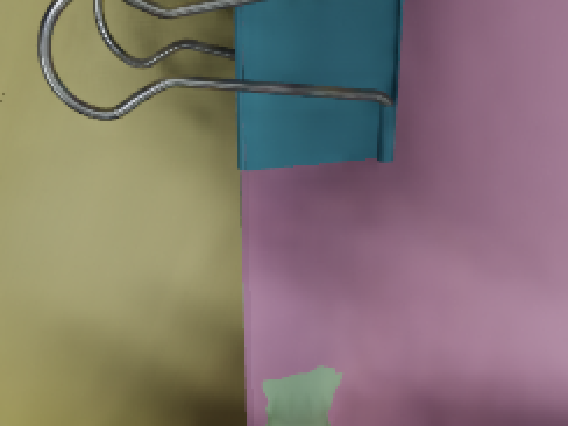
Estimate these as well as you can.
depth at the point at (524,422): 12.8 cm.
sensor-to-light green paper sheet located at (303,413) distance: 10.4 cm.
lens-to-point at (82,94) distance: 15.0 cm.
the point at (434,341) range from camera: 11.5 cm.
